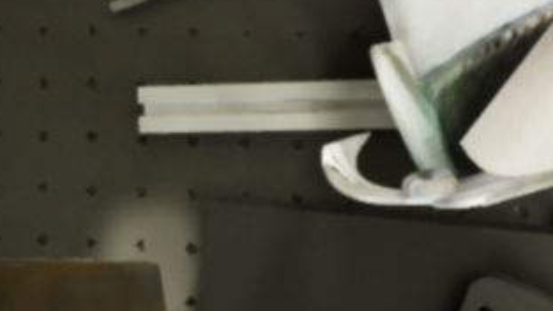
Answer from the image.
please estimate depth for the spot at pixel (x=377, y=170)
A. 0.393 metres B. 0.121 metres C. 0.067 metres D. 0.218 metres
A. 0.393 metres
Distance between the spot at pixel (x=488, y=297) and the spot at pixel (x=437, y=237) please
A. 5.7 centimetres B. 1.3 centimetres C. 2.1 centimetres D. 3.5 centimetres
D. 3.5 centimetres
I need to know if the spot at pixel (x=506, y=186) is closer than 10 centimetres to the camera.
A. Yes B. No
B. No
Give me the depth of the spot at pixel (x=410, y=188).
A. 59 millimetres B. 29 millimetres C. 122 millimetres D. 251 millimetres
D. 251 millimetres
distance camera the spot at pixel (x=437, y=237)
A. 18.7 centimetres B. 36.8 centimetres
B. 36.8 centimetres
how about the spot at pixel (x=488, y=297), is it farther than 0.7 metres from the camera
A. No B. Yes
A. No
